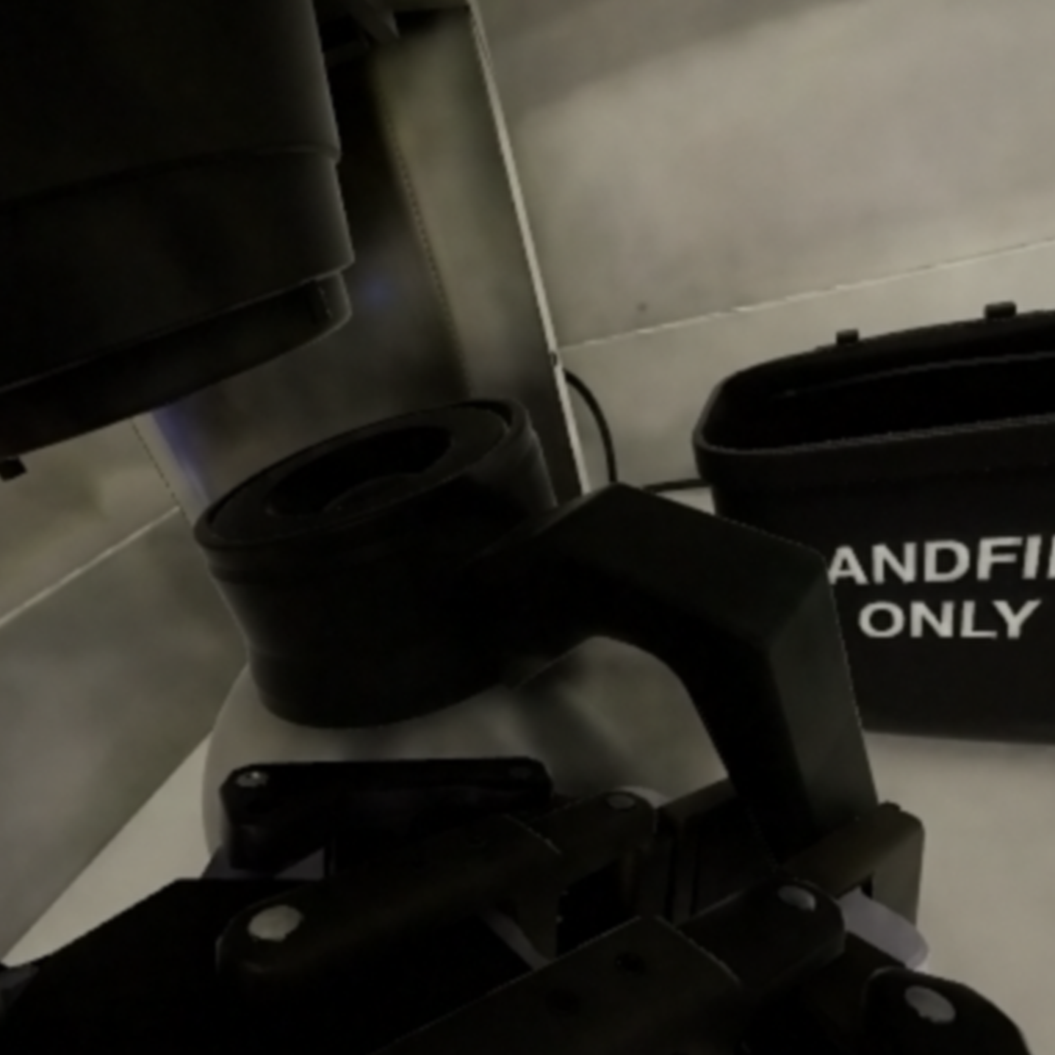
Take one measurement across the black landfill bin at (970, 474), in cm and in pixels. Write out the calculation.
True span ~ 20.1 cm
Edge pixels: (1003, 301), (1003, 744)
Span in pixels = 744 - 301 = 443 px
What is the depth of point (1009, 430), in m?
0.21
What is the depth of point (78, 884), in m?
0.39
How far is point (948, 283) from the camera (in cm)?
47.5
